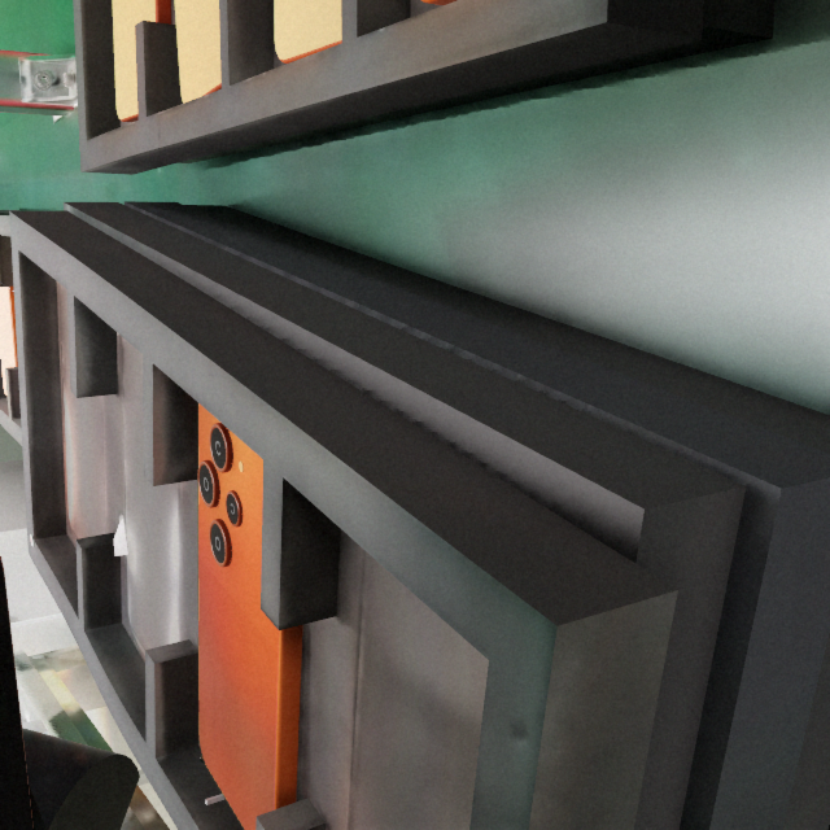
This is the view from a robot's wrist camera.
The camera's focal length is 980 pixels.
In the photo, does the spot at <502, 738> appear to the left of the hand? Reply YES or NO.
NO

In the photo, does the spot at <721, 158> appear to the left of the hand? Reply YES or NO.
NO

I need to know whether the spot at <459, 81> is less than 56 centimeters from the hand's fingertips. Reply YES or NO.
YES

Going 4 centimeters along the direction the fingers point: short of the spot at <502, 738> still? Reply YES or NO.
YES

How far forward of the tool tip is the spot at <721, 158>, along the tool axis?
It's 229 millimeters.

